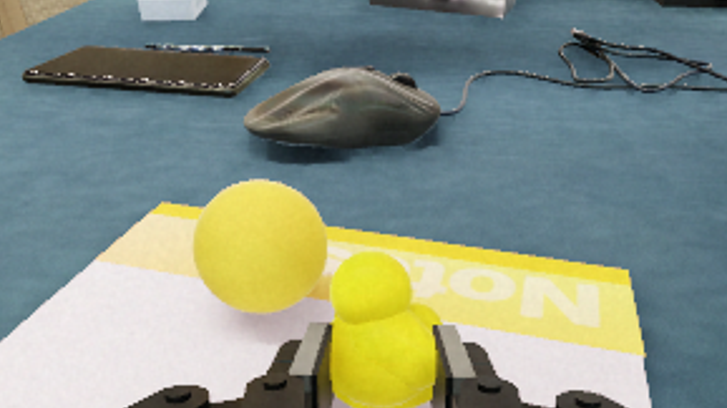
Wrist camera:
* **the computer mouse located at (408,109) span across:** 2 inches.
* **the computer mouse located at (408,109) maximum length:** 4 inches.
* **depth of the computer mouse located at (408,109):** 12 inches.
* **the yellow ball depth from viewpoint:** 7 inches.
